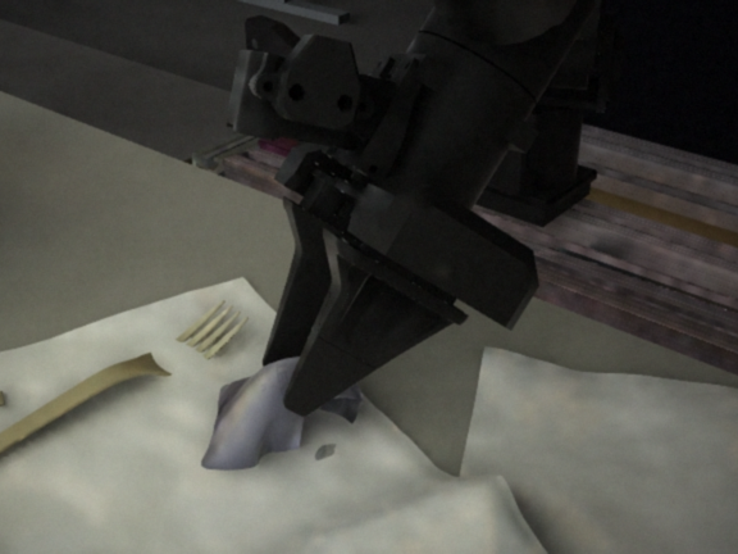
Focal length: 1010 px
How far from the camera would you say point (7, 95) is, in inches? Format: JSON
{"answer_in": 31}
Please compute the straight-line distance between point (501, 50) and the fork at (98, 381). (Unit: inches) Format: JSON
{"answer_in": 9}
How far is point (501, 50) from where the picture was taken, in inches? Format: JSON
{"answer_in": 15}
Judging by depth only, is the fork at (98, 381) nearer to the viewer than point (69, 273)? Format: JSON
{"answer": true}
